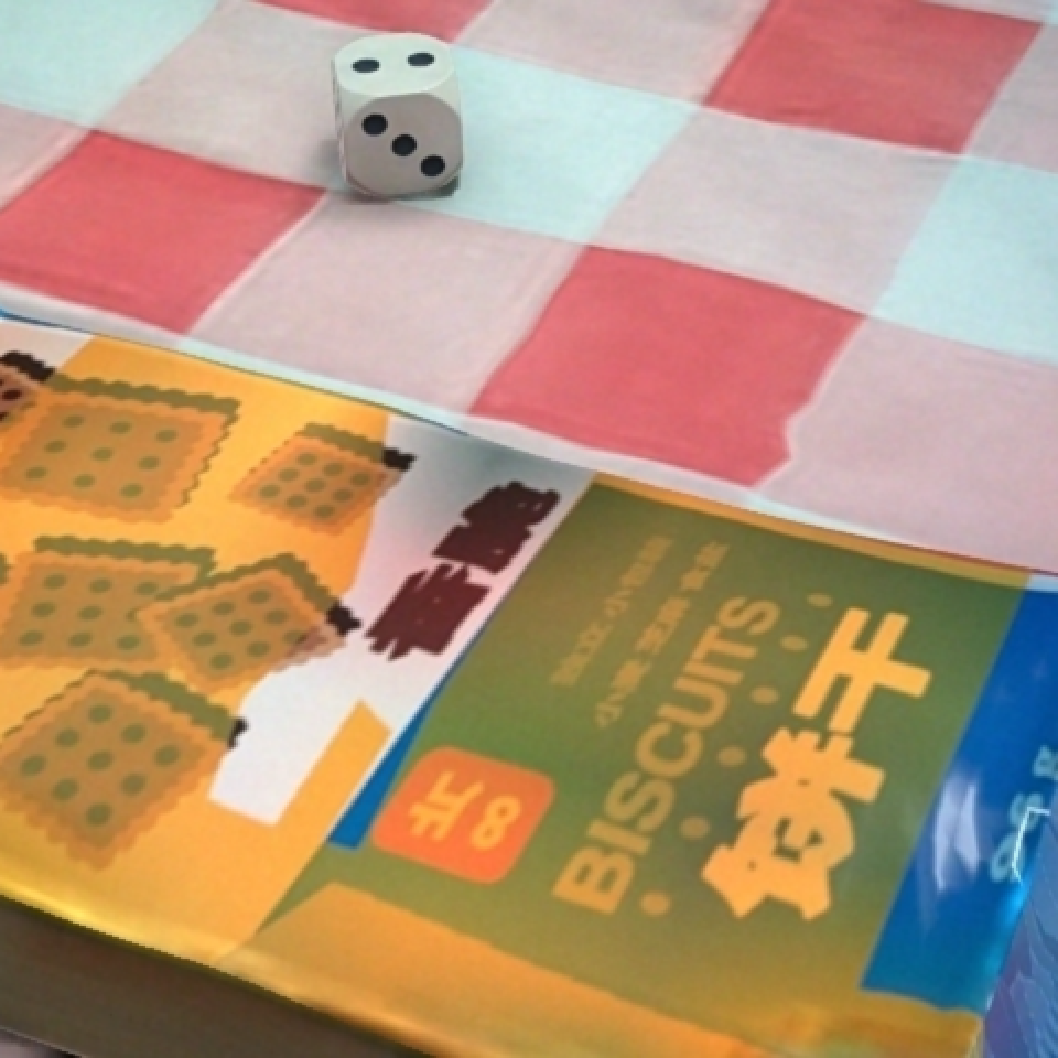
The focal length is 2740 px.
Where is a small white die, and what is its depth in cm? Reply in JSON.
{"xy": [382, 131], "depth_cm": 38.4}
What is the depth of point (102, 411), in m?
0.321
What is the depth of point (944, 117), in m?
0.396
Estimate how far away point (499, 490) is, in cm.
30.6
